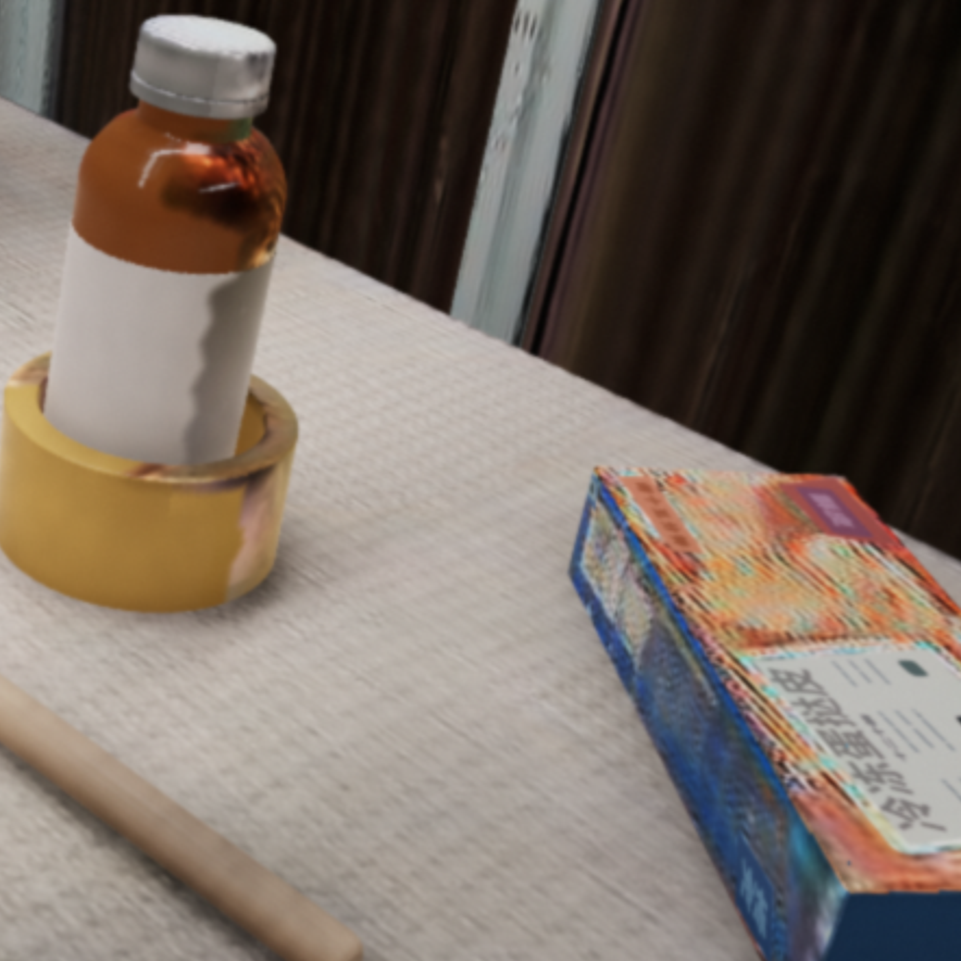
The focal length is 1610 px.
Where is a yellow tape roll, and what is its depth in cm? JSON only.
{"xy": [231, 525], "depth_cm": 50.1}
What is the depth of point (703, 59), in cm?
79.3
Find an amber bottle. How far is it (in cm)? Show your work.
Location: (181, 338)
Endpoints: (138, 460), (193, 115)
Apparent size = √((193 − 138)² + (460 − 115)²) = 349 px
Physical size ≈ 10.6 cm
Depth = focal length × physical size ÷ apparent size = 1610 × 10.6 ÷ 349 = 48.9 cm
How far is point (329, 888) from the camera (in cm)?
41.3
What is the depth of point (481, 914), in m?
0.41
